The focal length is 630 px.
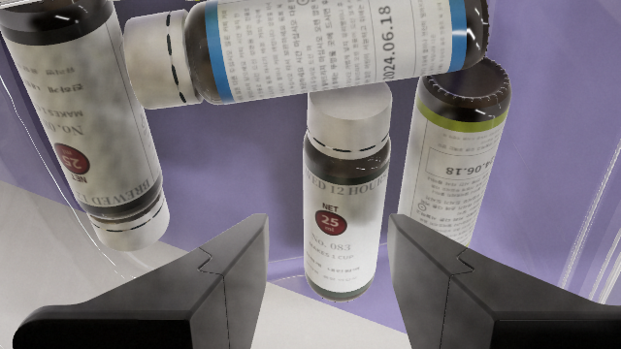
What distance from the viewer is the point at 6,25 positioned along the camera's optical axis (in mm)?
126

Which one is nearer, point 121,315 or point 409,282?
point 121,315

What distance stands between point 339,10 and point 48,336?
3.34 inches

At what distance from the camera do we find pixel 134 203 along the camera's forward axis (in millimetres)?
164

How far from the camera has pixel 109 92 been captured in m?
0.140

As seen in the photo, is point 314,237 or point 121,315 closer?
point 121,315

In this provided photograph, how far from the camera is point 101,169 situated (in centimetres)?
15.3

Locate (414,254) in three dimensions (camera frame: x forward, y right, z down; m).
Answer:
(0.140, 0.023, 0.018)

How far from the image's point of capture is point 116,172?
15.5 cm

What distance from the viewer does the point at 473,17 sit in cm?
13.3

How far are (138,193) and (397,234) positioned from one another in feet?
0.222

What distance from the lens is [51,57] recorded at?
0.423ft

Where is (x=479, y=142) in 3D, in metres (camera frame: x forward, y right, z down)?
(0.158, 0.043, -0.008)

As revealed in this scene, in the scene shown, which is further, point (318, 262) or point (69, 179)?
point (318, 262)

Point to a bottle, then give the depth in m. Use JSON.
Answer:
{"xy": [336, 264], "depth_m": 0.189}

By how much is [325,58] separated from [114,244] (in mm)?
84

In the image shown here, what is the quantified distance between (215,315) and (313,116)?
61 millimetres

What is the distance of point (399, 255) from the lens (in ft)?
0.503
